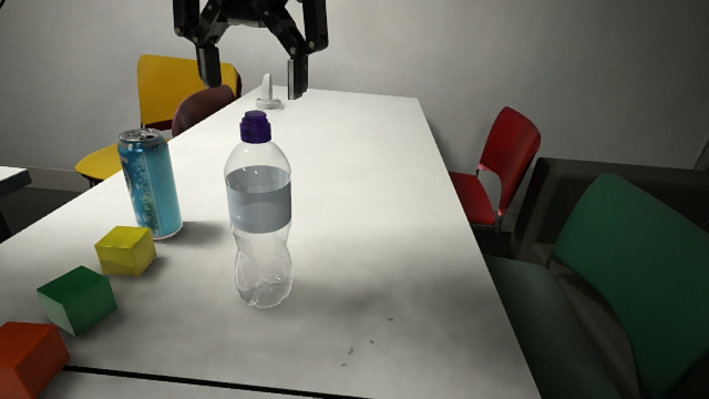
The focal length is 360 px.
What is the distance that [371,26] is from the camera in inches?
64.25

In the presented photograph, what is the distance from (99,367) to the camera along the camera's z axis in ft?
1.217

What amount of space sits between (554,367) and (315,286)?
0.601m

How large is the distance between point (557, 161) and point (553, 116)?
0.614m

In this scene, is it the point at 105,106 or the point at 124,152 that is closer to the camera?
the point at 124,152

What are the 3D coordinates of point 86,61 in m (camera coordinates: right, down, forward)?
(-1.347, -0.694, 1.787)

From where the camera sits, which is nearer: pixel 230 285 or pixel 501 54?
pixel 230 285

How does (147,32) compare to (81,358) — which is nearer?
(81,358)

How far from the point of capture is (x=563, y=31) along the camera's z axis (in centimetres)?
159.4

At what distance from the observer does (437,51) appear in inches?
65.55

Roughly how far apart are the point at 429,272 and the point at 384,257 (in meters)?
0.073

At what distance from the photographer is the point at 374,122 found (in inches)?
49.67

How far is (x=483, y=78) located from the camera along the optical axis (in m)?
1.707

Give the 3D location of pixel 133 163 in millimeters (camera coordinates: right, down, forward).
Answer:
(-312, -51, 500)

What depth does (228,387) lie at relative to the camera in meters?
0.371

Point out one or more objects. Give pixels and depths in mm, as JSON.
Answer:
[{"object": "white holder", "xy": [267, 92], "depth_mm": 1309}, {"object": "blue can", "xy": [153, 178], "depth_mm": 519}, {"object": "green cube", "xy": [85, 299], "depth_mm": 398}, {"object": "bottle", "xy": [258, 178], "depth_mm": 365}, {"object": "red chair", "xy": [499, 153], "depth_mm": 1503}, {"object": "yellow cube", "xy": [136, 247], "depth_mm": 482}]

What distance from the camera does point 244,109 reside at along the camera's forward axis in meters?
1.294

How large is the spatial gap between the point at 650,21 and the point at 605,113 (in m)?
0.410
